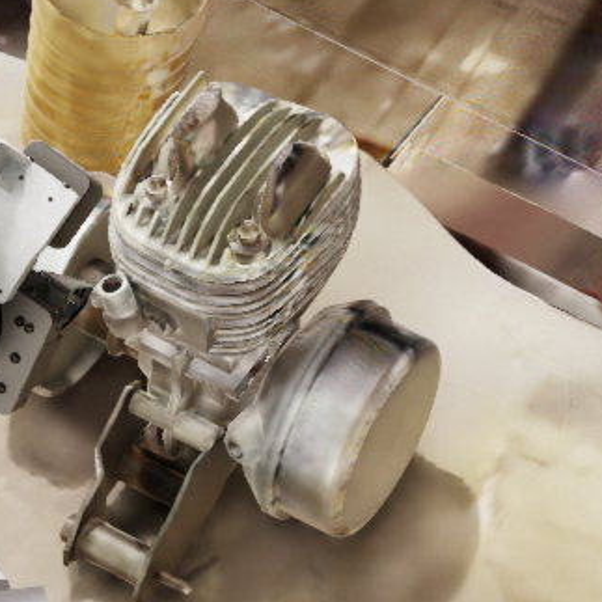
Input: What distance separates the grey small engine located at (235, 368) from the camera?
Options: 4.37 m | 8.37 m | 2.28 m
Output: 2.28 m
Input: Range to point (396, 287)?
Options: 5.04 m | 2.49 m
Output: 2.49 m
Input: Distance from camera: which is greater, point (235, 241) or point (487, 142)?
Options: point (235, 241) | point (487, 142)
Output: point (487, 142)
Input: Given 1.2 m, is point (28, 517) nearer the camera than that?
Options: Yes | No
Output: No
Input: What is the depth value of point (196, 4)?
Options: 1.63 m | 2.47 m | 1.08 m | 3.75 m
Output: 2.47 m
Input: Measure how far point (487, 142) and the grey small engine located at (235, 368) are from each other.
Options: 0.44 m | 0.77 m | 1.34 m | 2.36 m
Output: 0.44 m
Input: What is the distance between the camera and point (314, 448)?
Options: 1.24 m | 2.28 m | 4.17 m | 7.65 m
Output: 2.28 m
